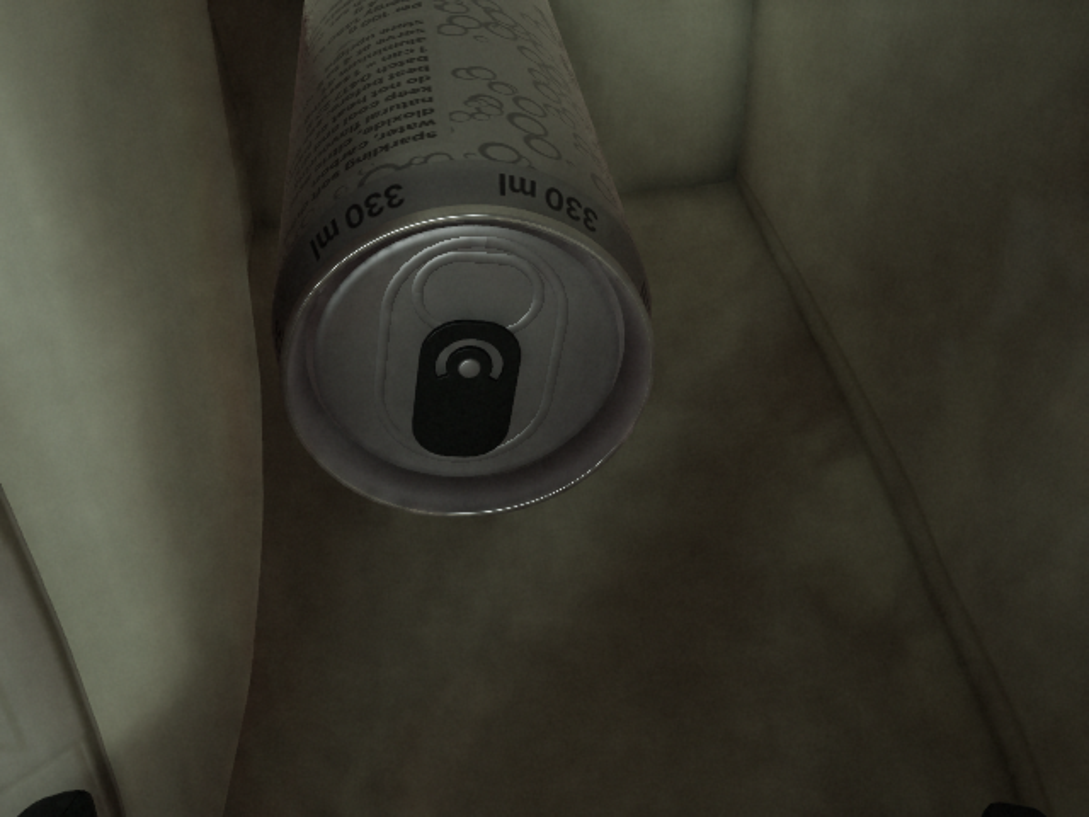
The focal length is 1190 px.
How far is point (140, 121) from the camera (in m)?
0.105
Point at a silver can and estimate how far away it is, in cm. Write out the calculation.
Location: (421, 213)
Endpoints: (277, 258), (641, 258)
Span in pixels = 641 − 277 = 364 px
Physical span ≈ 5.1 cm
Distance from the camera = focal length × physical span / span in pixels = 1190 × 5.1 / 364 = 16.7 cm
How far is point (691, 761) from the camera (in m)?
0.195
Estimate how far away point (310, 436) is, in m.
0.172
